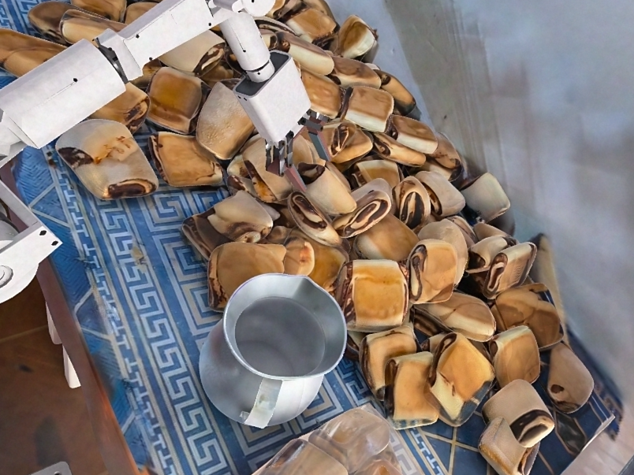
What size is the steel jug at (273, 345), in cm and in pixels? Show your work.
Actual span ≈ 20.2 cm
Endpoints: (226, 415), (315, 283)
Span in pixels = √((315 - 226)² + (415 - 283)²) = 159 px
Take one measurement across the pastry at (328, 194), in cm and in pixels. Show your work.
Actual span ≈ 11.5 cm
Endpoints: (298, 164), (347, 213)
Span in pixels = √((347 - 298)² + (213 - 164)²) = 69 px
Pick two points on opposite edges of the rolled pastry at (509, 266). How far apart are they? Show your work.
Actual span ≈ 10.5 cm
Endpoints: (498, 294), (520, 243)
Span in pixels = √((520 - 498)² + (294 - 243)²) = 56 px
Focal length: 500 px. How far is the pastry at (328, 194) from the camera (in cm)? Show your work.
Distance = focal length × actual span / span in pixels = 500 × 11.5 / 69 = 83.3 cm
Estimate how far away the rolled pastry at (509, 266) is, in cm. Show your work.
Distance = focal length × actual span / span in pixels = 500 × 10.5 / 56 = 93.8 cm
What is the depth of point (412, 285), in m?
0.84
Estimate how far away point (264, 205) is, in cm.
86.4
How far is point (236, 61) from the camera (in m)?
0.94
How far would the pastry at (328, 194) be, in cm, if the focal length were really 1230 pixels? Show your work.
Distance = focal length × actual span / span in pixels = 1230 × 11.5 / 69 = 205.0 cm
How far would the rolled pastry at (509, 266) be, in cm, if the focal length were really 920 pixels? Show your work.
Distance = focal length × actual span / span in pixels = 920 × 10.5 / 56 = 172.5 cm
